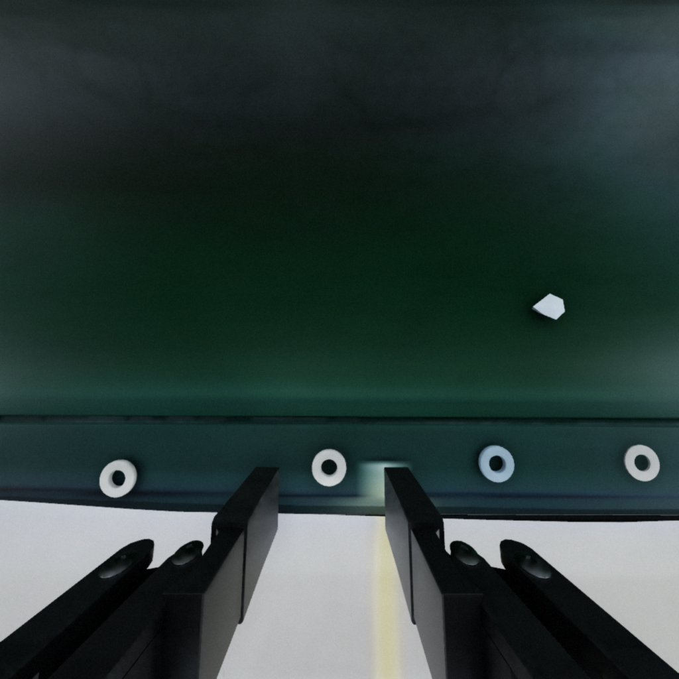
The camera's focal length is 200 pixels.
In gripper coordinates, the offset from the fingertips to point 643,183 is 0.164m right, 0.135m up and 0.035m forward.
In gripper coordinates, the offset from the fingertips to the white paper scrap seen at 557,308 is 0.105m right, 0.066m up and 0.030m forward.
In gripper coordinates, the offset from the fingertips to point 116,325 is 0.107m left, 0.058m up and 0.035m forward.
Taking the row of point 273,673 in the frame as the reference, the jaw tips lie above it.
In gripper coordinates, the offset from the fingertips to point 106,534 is 0.090m left, 0.027m down and 0.025m forward.
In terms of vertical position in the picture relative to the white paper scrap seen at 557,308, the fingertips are further down.
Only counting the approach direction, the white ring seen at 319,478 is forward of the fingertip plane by 0.025m.
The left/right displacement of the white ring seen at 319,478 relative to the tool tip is 0.005m left.
